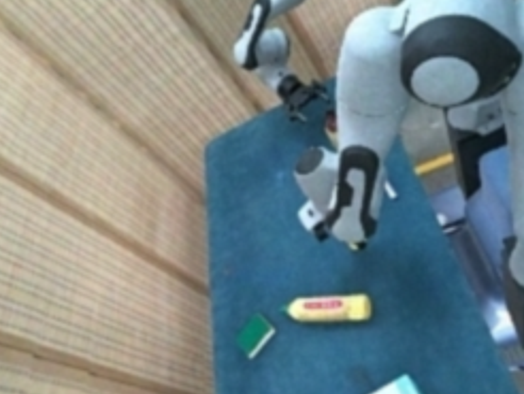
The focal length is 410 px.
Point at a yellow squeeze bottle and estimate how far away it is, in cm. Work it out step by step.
Position in the image: (318, 305)
Edge pixels: (287, 308), (370, 308)
Size in the image = 370 - 287 = 83 px
Physical size ≈ 21.5 cm
Depth = focal length · physical size / size in the image = 410 · 21.5 / 83 = 106.2 cm
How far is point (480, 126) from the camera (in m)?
1.13
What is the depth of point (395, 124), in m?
0.60
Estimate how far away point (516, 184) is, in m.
0.60
